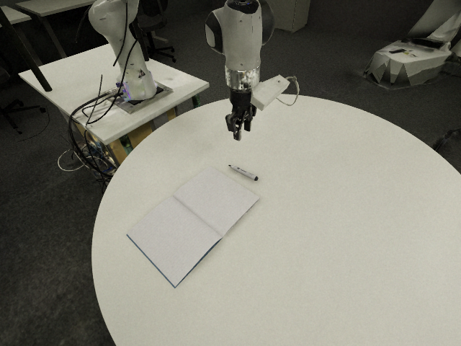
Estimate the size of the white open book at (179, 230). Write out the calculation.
True size ≈ 35.1 cm
Edges: (149, 261), (231, 179)
Size in the image = √((231 − 149)² + (261 − 179)²) = 116 px
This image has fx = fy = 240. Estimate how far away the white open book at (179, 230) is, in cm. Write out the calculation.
Depth = focal length × true size ÷ size in the image = 240 × 35.1 ÷ 116 = 72.6 cm
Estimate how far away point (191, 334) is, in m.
0.524
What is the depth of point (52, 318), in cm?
121.2
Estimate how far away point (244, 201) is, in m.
0.748
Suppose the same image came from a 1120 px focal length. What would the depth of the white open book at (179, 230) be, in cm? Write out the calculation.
Depth = focal length × true size ÷ size in the image = 1120 × 35.1 ÷ 116 = 338.9 cm
